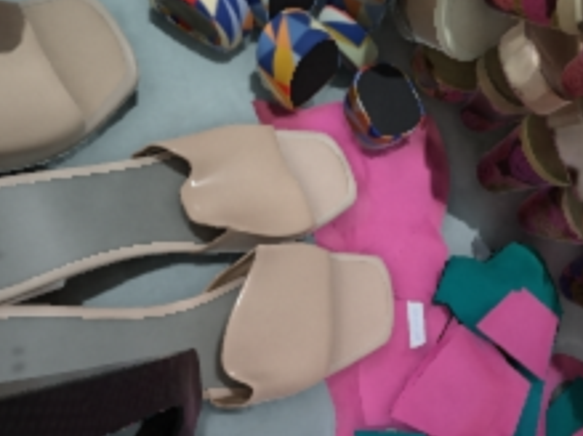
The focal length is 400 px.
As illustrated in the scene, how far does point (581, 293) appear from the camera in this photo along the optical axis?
0.30 m

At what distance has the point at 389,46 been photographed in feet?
1.14

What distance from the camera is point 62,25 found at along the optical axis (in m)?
0.28

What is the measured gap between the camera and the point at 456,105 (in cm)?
35.2

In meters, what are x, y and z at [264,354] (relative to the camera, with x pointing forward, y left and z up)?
(0.243, 0.008, -0.081)

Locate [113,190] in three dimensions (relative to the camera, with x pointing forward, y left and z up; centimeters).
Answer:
(25.0, 8.8, 1.5)

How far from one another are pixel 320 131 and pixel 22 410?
283 millimetres

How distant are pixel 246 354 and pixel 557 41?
314 millimetres

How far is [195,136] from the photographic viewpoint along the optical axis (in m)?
0.28

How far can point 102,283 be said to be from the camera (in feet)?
0.90

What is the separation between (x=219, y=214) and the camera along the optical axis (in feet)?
0.87

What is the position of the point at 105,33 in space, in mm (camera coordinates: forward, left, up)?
(279, 102, 113)

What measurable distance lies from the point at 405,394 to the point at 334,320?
78 mm

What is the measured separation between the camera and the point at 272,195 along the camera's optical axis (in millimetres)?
281

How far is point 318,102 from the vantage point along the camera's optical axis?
324mm
